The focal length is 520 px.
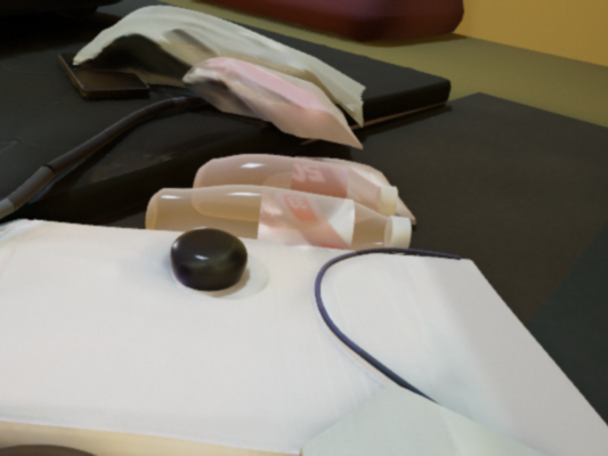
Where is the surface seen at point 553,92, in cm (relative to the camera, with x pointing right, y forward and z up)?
(54.4, 114.9, 29.4)

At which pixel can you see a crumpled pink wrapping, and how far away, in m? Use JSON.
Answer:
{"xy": [211, 82], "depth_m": 0.556}

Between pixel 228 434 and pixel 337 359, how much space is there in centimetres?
7.8

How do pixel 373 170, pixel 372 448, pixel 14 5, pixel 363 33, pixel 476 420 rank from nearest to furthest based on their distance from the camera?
pixel 372 448, pixel 476 420, pixel 373 170, pixel 14 5, pixel 363 33

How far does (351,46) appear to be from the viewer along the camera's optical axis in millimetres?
1359

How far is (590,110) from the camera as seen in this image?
1.05 m

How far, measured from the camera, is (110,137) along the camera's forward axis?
1.501 feet

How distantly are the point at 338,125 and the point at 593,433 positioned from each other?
0.38 meters

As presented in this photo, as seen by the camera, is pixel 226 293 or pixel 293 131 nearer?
pixel 226 293

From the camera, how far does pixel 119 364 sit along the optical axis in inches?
10.46

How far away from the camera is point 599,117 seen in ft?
3.27

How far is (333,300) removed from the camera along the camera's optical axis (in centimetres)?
33.6

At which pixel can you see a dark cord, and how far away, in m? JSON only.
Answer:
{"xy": [53, 168], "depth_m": 0.384}

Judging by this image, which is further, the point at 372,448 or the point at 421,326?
the point at 421,326

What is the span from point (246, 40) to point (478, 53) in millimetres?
1085

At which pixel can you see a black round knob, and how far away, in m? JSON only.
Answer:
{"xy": [207, 252], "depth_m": 0.328}

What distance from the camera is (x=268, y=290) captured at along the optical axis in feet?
1.10

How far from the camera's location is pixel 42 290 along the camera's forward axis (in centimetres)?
30.8

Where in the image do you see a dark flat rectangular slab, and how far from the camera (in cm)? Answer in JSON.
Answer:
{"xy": [98, 86], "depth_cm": 57.0}

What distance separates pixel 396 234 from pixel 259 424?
208 mm

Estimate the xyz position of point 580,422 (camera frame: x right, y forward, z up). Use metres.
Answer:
(0.143, 0.274, -0.101)

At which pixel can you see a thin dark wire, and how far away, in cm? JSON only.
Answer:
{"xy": [408, 387], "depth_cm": 27.0}
